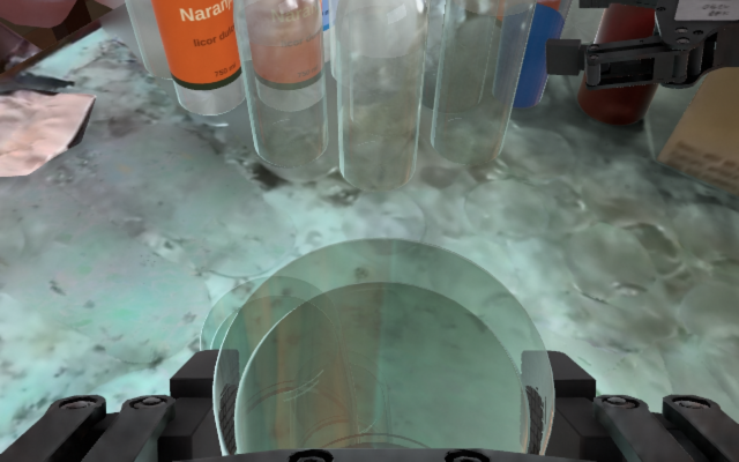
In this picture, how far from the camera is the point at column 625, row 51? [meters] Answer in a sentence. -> The estimated depth of the point at column 625, row 51 from the camera is 0.329 m.
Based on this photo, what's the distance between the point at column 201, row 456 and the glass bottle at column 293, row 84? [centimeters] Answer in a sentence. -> The point at column 201, row 456 and the glass bottle at column 293, row 84 are 45.9 cm apart.
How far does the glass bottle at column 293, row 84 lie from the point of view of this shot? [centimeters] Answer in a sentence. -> The glass bottle at column 293, row 84 sits 52.5 cm from the camera.
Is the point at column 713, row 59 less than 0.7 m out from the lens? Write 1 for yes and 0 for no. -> 1
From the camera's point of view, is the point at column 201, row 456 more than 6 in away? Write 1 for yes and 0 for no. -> 0
